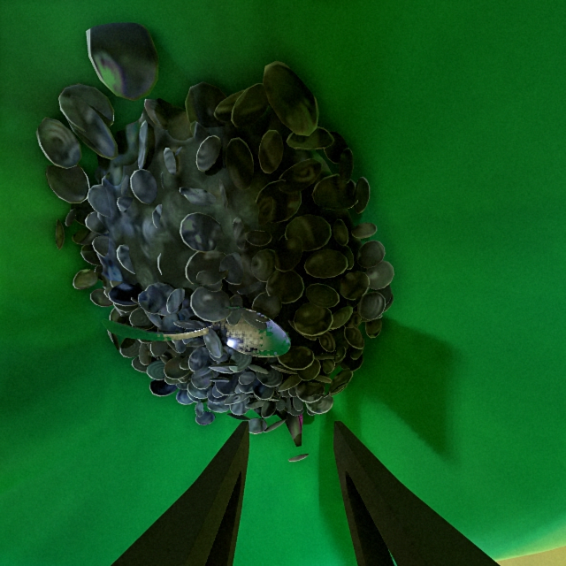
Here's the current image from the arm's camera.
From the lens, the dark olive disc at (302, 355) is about 0.133 metres away.
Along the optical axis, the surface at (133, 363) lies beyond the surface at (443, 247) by 0.093 metres.
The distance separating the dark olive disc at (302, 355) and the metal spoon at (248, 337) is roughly 0.042 metres.
